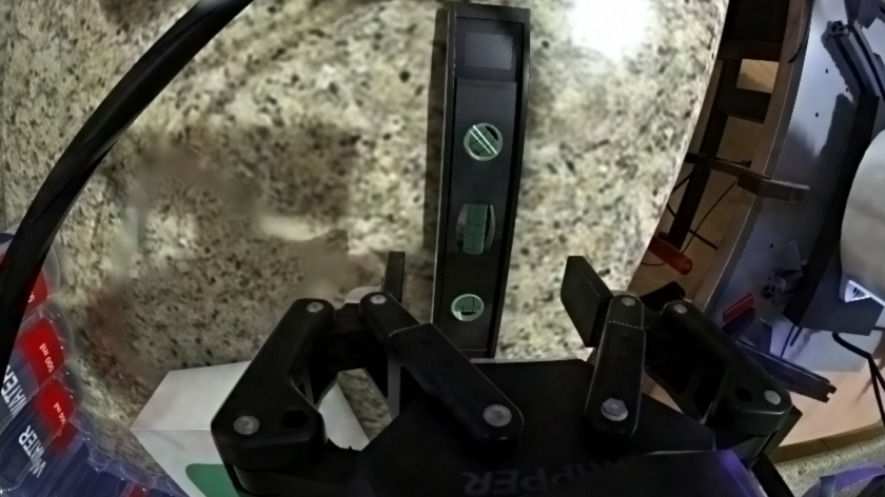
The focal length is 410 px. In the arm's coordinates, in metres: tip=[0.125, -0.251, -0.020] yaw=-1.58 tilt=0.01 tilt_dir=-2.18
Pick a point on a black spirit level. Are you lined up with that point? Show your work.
Black spirit level: at (490, 88)
Where the gripper would land: (473, 231)
Offset right in the picture ≈ 0.003 m
Offset up in the picture ≈ 0.073 m
Picture right, in the arm's axes = (cos(yaw), sin(yaw)) = (cos(-1.58), sin(-1.58)) = (-0.009, -1.000)
Picture up, in the arm's axes = (-sin(yaw), cos(yaw)) = (1.000, -0.009)
Move = offset right × picture right + offset up × picture up = 0.003 × (-0.009, -1.000) + 0.073 × (1.000, -0.009) = (0.073, -0.004) m
Goal = tip + move = (0.125, -0.251) + (0.073, -0.004) = (0.198, -0.255) m
Length of the move = √(0.073² + (-0.004)²) = 0.073 m
Lined up (within 0.02 m)? 0.073 ≥ 0.02, so no
